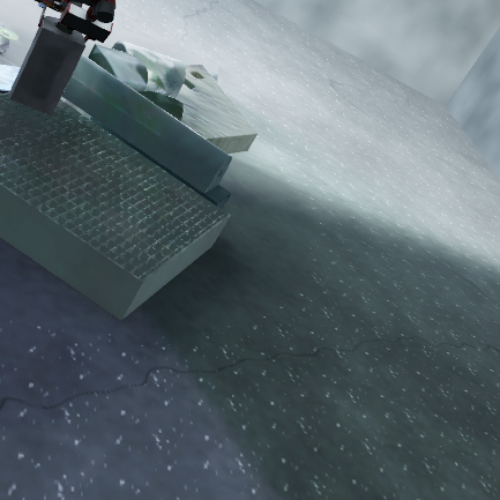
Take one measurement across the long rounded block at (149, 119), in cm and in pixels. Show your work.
Real size ≈ 18.1 cm
Opposite edges: (132, 144), (159, 106)
Size in the image = sqrt((159 - 132)^2 + (144 - 106)^2) = 47 px
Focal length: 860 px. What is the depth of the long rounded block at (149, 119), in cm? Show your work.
Depth = focal length * real size / size in the image = 860 * 18.1 / 47 = 331.2 cm
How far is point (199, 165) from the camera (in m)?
3.343
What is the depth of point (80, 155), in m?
3.103
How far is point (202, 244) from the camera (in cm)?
319.6
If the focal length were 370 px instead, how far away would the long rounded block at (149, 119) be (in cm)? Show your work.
Depth = focal length * real size / size in the image = 370 * 18.1 / 47 = 142.5 cm
